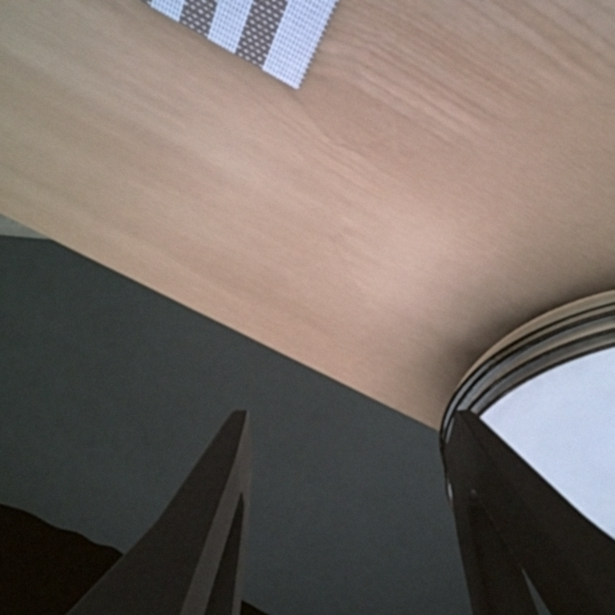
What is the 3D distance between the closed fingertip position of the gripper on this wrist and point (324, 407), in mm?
1184

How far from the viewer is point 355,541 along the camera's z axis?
1600mm

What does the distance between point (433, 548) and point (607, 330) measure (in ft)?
5.218

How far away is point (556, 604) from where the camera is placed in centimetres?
6.0

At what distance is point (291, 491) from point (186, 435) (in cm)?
36.1

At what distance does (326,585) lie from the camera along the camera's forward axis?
1.804 m

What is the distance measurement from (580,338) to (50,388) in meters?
1.497

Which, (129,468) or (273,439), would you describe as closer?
(273,439)

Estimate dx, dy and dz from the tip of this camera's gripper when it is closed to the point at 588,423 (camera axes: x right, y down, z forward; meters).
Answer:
(0.119, 0.028, 0.123)

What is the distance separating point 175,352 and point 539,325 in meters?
1.126

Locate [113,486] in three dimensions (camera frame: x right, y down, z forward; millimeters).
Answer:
(-649, 598, 1654)

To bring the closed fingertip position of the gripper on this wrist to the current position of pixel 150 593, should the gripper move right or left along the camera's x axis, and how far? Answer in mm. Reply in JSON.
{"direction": "left", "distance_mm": 26}

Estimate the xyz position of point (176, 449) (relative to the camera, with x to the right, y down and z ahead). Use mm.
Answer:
(-390, 423, 1473)

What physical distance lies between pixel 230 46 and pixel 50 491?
1.940 metres

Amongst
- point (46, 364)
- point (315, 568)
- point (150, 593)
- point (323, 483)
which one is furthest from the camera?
point (315, 568)

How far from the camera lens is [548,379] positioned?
0.212 m

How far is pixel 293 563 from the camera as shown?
174.9 centimetres

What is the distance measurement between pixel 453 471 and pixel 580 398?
14.9cm

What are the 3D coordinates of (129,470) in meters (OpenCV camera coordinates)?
(-0.569, 0.521, 1.582)

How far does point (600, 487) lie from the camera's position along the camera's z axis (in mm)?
249

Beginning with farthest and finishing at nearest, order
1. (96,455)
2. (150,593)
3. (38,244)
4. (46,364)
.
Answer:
(96,455) > (46,364) > (38,244) > (150,593)

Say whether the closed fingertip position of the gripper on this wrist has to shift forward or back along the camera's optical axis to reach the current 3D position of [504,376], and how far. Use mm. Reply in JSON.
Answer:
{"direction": "forward", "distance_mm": 92}

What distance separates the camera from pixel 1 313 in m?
1.261

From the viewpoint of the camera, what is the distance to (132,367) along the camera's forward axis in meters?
1.295

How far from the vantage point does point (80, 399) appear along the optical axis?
141.3cm

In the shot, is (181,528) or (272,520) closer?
(181,528)

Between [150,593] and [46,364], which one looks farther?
[46,364]
